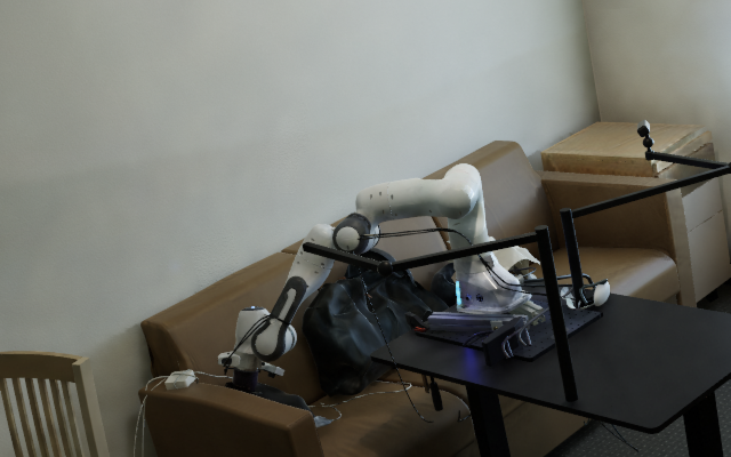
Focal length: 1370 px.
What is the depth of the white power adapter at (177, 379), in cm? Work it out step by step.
True size ≈ 9.3 cm
Opposite edges: (164, 382), (195, 376)
Size in pixels = √((195 − 164)² + (382 − 376)²) = 32 px
Depth = focal length × true size ÷ size in pixels = 1370 × 9.3 ÷ 32 = 398.2 cm
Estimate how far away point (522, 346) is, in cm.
372.8
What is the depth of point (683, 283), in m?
5.021
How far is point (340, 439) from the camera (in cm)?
410.5
